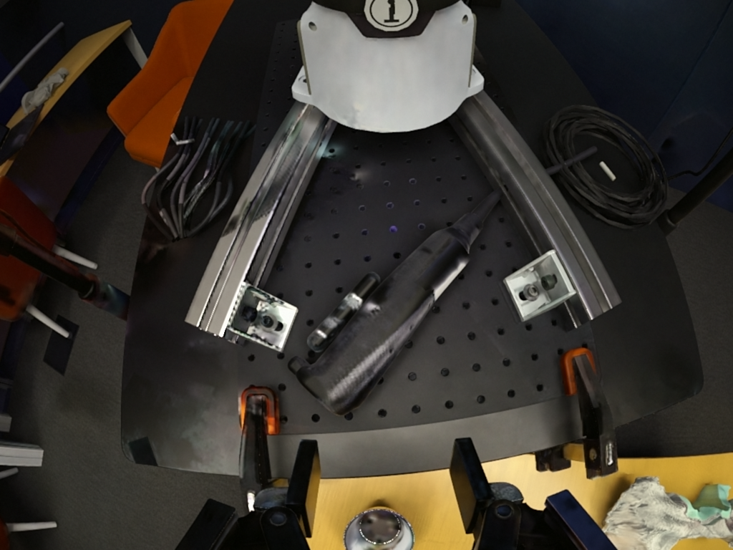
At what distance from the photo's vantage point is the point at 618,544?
28.0 cm

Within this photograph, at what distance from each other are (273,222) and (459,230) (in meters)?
0.149

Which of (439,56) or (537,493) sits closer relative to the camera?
(439,56)

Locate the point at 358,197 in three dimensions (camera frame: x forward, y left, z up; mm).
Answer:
(317, 8, 72)

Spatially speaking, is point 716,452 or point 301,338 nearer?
point 301,338

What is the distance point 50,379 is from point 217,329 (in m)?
1.810

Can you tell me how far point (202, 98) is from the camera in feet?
1.376

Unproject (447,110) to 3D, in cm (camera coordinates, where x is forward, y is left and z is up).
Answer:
(27.4, -7.1, 14.4)

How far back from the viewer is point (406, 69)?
226mm

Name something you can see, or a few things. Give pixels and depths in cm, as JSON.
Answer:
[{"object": "crumpled grey sheet", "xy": [33, 100], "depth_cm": 82.5}]

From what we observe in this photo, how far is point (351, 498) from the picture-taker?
0.373 m

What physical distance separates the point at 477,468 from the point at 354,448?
15.7cm

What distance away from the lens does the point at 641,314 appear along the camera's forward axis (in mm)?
268

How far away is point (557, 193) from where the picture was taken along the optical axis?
0.862 ft

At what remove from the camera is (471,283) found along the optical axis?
279 millimetres

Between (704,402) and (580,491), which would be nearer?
(580,491)

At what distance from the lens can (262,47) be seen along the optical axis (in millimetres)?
461

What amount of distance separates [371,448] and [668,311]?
33.0 cm
